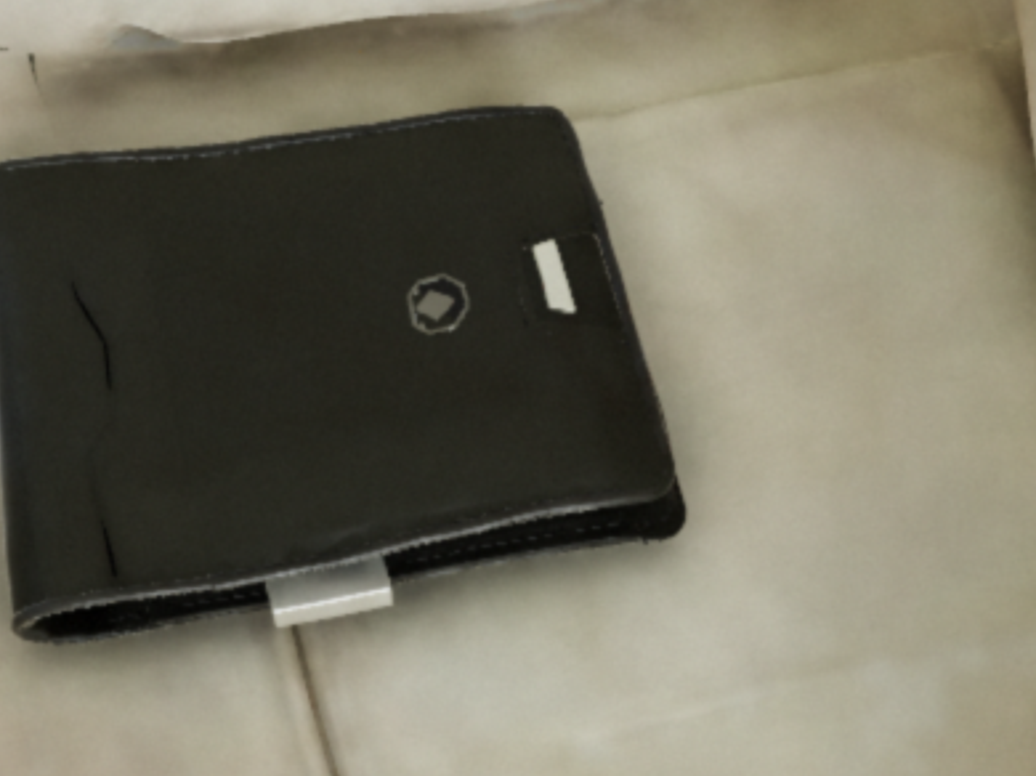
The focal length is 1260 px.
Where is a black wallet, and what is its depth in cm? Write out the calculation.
Location: (160, 298)
Edge pixels: (299, 133), (353, 613)
Apparent span = √((353 − 299)² + (613 − 133)²) = 483 px
True span ≈ 8.8 cm
Depth = focal length × true span ÷ apparent span = 1260 × 8.8 ÷ 483 = 23.0 cm
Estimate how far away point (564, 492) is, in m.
0.21
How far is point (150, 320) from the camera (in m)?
0.21
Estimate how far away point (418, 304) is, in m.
0.22
